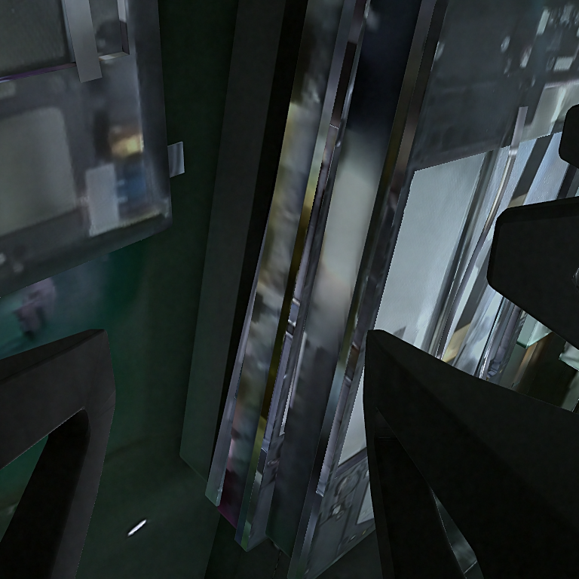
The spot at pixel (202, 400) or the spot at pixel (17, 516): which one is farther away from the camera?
the spot at pixel (202, 400)
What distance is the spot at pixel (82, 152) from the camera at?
about 20 centimeters
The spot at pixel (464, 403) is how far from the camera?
about 6 centimeters
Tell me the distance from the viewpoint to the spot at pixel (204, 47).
about 23 centimeters
